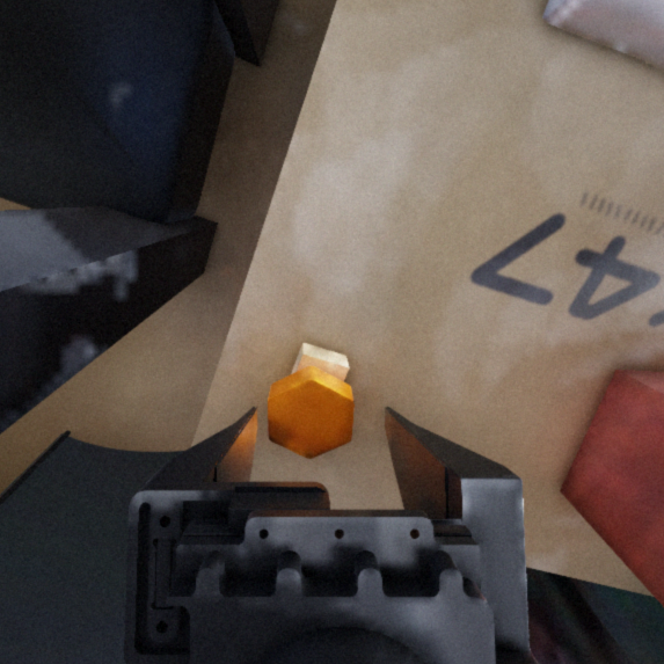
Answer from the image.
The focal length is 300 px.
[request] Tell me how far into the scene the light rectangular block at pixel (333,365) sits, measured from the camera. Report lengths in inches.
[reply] 7.0 in
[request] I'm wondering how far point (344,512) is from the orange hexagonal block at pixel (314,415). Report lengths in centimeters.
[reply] 8.4 cm
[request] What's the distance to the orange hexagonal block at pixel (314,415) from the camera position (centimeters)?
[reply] 17.3 cm
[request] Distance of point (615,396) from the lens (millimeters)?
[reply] 220 mm
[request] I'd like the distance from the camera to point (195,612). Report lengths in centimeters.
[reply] 8.1 cm
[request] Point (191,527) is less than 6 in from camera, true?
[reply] yes
